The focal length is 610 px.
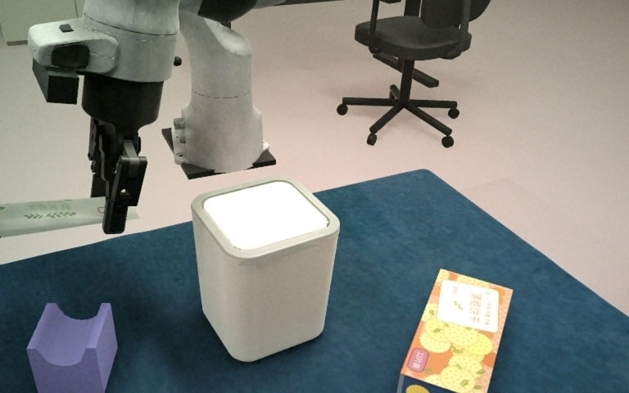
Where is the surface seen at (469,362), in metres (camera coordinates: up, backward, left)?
(-0.187, -0.688, -0.175)

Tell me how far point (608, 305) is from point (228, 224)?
0.554m

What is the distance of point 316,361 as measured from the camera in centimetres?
73.9

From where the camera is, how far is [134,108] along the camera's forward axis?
585mm

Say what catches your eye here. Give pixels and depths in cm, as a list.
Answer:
- white tube [89,214]: 63.8 cm
- purple holder [79,349]: 67.3 cm
- white bin [239,226]: 68.2 cm

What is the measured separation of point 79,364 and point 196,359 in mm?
136

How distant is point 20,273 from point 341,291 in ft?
1.473

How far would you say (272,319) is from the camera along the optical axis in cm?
70.5

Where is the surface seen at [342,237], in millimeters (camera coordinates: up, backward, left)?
(-64, -968, -45)

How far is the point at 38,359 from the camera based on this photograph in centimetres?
64.7

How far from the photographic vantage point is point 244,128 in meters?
1.106

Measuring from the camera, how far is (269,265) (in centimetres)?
65.4

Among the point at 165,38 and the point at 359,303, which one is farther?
the point at 359,303

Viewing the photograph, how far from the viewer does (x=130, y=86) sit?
1.879ft

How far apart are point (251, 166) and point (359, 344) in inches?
18.81

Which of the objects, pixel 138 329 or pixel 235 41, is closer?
pixel 138 329

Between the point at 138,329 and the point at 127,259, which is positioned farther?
the point at 127,259

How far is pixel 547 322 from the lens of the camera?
820 millimetres
